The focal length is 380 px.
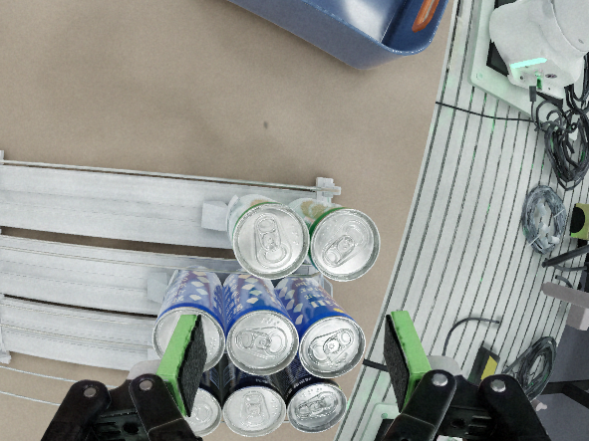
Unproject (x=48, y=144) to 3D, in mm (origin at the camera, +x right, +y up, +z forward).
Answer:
(-262, 78, 342)

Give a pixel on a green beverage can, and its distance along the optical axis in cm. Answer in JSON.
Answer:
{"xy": [340, 247], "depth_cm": 26.9}

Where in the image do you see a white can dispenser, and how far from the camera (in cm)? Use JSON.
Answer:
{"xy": [106, 337], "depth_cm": 36.7}

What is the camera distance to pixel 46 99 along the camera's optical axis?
0.335m

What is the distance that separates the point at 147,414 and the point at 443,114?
608 mm

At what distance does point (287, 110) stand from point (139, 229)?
19.6 cm

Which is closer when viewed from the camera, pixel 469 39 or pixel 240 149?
pixel 240 149

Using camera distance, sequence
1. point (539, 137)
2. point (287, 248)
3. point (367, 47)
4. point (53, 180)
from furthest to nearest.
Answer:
point (539, 137) > point (53, 180) > point (367, 47) > point (287, 248)

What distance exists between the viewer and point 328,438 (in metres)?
0.446

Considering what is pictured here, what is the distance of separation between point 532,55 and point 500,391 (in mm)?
612

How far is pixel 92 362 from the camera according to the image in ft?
1.200

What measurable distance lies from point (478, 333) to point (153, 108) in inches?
25.86

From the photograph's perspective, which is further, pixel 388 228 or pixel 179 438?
pixel 388 228

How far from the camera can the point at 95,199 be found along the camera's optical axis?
350 mm

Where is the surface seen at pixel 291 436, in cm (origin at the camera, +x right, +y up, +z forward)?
(-0.5, -27.6, 43.5)

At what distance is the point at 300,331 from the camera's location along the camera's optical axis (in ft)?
0.903

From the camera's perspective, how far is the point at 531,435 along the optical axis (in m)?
0.078

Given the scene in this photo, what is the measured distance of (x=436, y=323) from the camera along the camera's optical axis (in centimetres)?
61.8

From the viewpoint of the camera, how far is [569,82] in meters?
0.545
